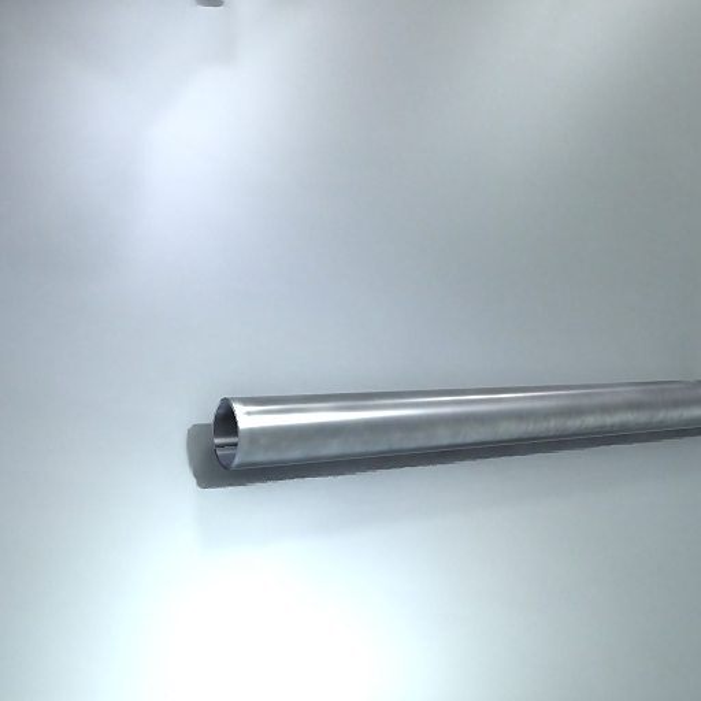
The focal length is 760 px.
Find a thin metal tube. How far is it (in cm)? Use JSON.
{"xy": [277, 442], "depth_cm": 21.2}
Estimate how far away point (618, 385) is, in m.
0.294
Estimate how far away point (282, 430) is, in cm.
21.2
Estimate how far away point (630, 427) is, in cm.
29.2
